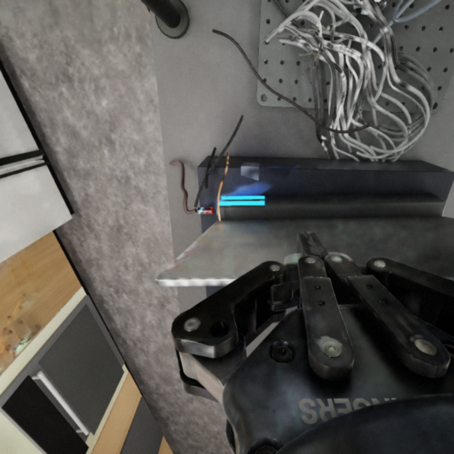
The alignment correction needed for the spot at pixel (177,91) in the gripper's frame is 16.4 centimetres left and 13.1 centimetres up.
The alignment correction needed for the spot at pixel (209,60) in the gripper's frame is 10.7 centimetres left and 17.6 centimetres up.
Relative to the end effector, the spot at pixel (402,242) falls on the right.
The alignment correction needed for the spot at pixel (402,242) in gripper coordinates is 10.1 centimetres right and 2.4 centimetres down.
